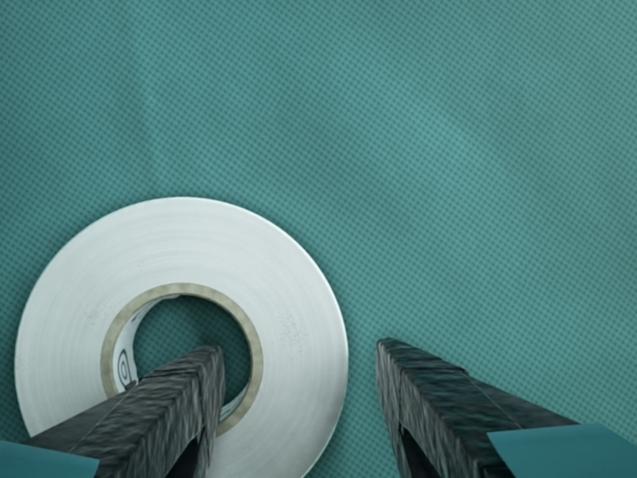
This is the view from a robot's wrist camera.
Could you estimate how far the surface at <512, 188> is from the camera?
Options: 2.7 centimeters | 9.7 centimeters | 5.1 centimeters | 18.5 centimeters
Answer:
18.5 centimeters
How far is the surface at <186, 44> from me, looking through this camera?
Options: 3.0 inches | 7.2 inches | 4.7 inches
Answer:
7.2 inches
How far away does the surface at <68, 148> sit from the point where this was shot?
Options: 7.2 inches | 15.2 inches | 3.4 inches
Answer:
7.2 inches
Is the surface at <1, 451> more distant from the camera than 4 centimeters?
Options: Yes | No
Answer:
Yes
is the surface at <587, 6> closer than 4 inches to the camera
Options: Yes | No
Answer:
No
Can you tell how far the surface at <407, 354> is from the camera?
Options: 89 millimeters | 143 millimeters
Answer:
143 millimeters
